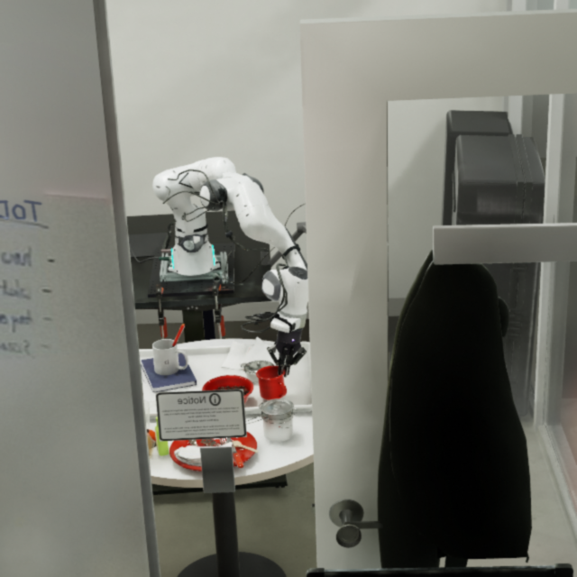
- real distance the white mug seen at 166,361 to the red bowl seen at 220,382: 0.21 m.
- distance camera to the red bowl seen at 220,382: 3.85 m.
- the notebook seen at 167,384 → the spot at 93,543 length: 1.21 m.
- the red mug seen at 270,373 distance from viewpoint: 3.82 m.
- distance between the steel canister seen at 276,429 and the red mug seen at 270,373: 0.29 m.
- the white mug seen at 166,361 distance to camera: 3.94 m.
- the steel canister seen at 276,429 z distance from camera: 3.57 m.
- the spot at 563,78 → the spot at 252,445 length: 1.60 m.
